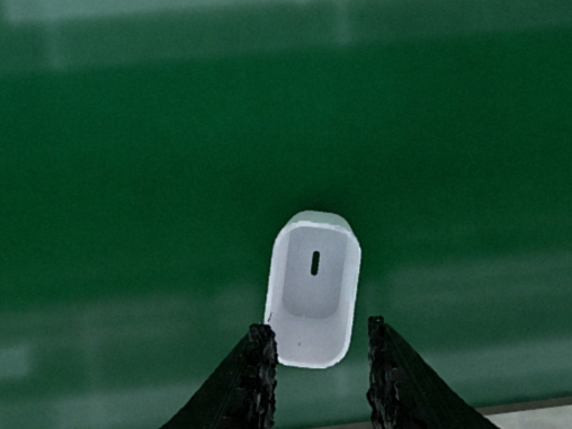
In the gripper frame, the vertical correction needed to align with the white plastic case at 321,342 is 0.036 metres down.
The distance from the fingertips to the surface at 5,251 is 0.146 metres.
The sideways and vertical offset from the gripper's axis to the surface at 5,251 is 0.123 metres left and 0.019 metres down.
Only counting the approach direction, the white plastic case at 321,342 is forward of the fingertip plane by 0.038 metres.
